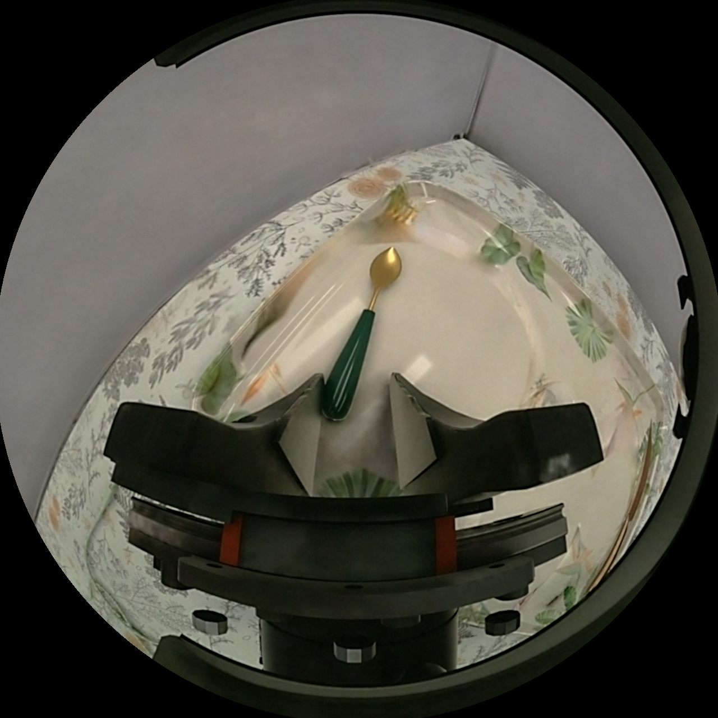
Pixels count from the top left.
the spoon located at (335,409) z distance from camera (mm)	142
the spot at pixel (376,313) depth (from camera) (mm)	172
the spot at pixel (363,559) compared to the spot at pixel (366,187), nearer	spot at pixel (363,559)
